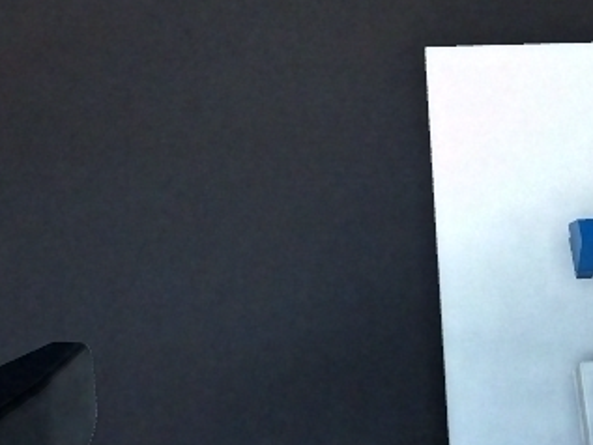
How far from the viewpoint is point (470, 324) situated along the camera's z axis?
0.383 metres

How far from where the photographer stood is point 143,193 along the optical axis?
0.432 m

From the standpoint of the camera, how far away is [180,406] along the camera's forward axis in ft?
1.264

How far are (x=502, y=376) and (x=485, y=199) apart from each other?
79mm

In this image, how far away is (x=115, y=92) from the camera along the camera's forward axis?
46.0 cm

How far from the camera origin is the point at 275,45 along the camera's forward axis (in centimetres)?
46.5

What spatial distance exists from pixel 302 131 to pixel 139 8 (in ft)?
0.376

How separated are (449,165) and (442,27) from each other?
0.084 metres

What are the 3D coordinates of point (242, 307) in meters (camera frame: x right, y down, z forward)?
(-0.022, 0.035, 0.402)

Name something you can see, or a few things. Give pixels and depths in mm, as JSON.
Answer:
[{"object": "small blue angular block", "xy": [582, 242], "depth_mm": 367}]

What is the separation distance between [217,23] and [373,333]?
18.2cm

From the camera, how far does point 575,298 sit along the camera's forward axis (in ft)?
1.260

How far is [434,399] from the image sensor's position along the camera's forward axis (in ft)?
1.237

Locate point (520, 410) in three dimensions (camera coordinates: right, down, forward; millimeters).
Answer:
(86, 72, 365)

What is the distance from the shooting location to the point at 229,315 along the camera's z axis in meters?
0.401
